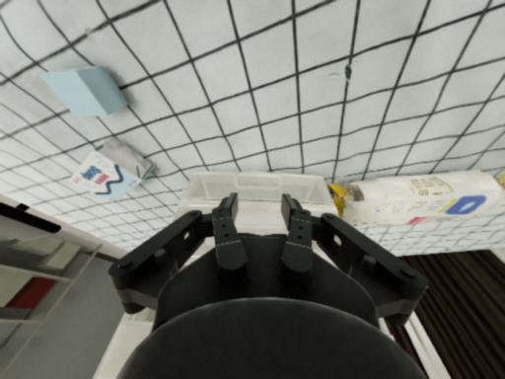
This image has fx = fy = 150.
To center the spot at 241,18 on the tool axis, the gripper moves 1.7 cm to the left and 15.7 cm up.
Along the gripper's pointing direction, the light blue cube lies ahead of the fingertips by 1.0 cm.
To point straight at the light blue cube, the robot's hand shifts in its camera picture up.
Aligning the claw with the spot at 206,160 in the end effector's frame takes 7.9 cm to the left and 3.3 cm up.
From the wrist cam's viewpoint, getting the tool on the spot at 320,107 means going up.
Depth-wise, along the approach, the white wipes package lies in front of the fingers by 4.6 cm.
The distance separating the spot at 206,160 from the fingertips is 11.7 cm.
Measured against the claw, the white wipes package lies right.
